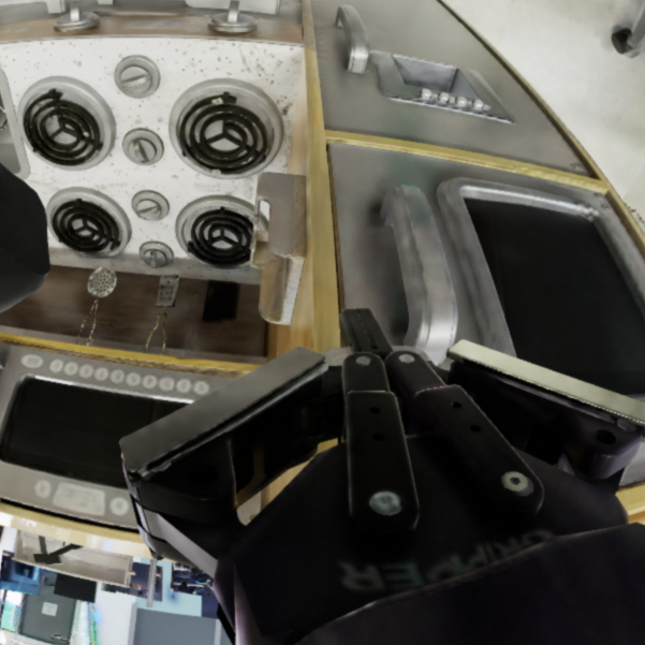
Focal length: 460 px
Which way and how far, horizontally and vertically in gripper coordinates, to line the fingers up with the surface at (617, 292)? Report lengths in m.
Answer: You'd move 0.192 meters to the right and 0.014 meters down.
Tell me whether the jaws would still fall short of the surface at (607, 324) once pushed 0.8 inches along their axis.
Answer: yes
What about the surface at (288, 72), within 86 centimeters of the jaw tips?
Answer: yes
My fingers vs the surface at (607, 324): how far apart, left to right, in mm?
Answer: About 167 millimeters to the right, I think.
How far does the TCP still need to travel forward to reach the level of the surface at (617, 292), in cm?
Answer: Roughly 6.3 centimeters.
